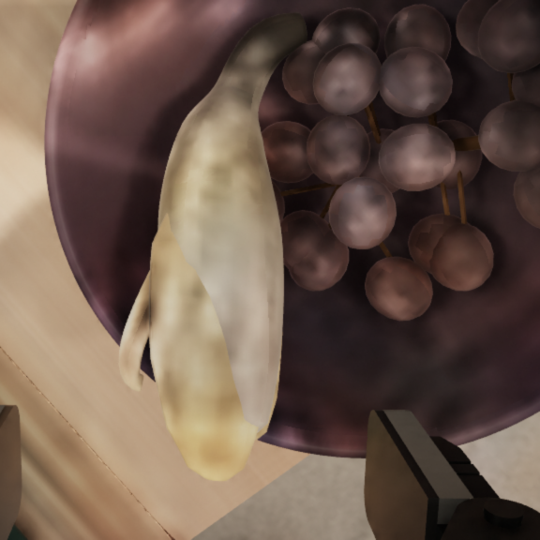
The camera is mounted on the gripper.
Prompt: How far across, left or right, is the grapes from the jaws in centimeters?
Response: 6.1 right

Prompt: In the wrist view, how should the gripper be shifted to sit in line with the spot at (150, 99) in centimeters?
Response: 1.3 left, 6.6 up

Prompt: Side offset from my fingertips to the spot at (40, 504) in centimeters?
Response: 5.8 left

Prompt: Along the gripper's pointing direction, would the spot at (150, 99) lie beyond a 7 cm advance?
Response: Yes.

